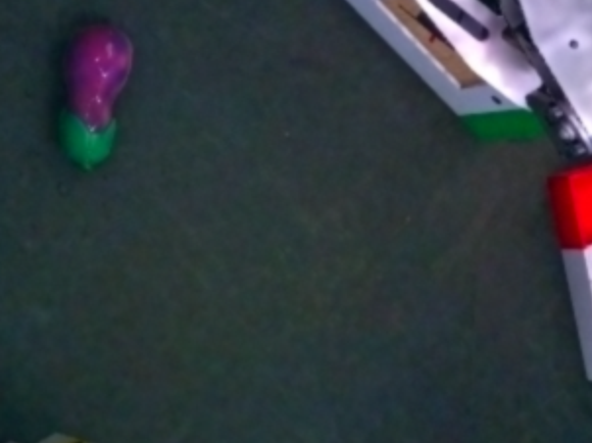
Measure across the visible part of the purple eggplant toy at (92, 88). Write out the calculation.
Physical size ≈ 8.2 cm
Endpoints: (79, 168), (103, 25)
Apparent size = √((103 − 79)² + (168 − 25)²) = 145 px
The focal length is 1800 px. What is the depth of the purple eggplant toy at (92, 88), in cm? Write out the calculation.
Depth = focal length × physical size / apparent size = 1800 × 8.2 / 145 = 101.8 cm
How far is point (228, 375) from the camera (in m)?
1.067
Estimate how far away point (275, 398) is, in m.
1.081
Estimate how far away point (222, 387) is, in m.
1.065
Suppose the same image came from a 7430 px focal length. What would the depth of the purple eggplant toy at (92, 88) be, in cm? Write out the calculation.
Depth = focal length × physical size / apparent size = 7430 × 8.2 / 145 = 420.2 cm
